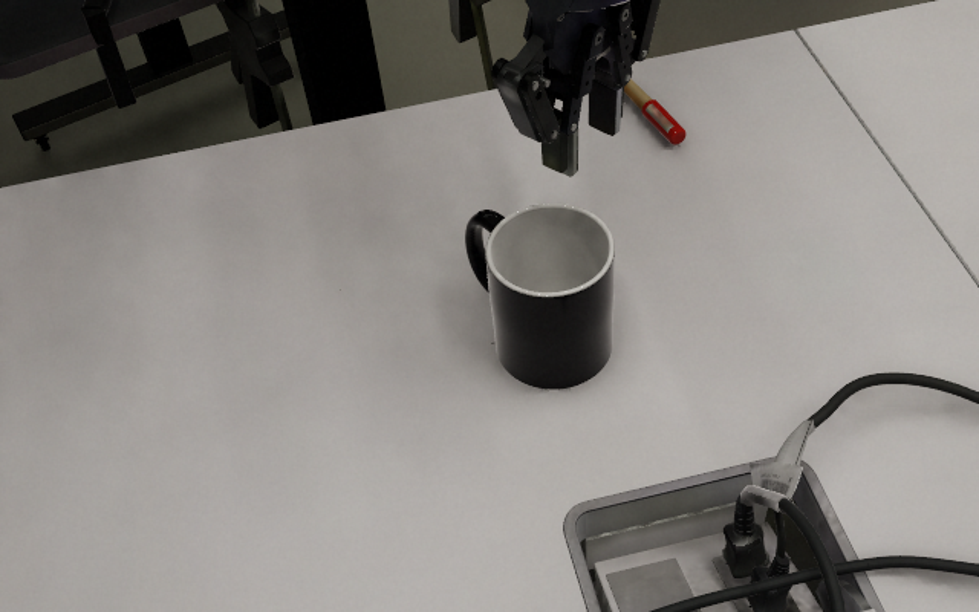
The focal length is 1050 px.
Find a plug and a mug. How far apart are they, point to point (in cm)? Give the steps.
Plug: pixel (744, 545), depth ≈ 64.5 cm
Mug: pixel (562, 348), depth ≈ 67.8 cm
Gap across the image ≈ 16.2 cm
Depth gap = 67.8 − 64.5 = 3.3 cm
Total distance = √(gap across the image² + depth gap²) = √(16.2² + 3.3²) = 16.5 cm
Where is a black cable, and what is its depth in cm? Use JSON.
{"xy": [969, 393], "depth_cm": 66.1}
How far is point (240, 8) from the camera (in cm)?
88.4
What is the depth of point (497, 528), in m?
0.65
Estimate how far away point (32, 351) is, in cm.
77.1
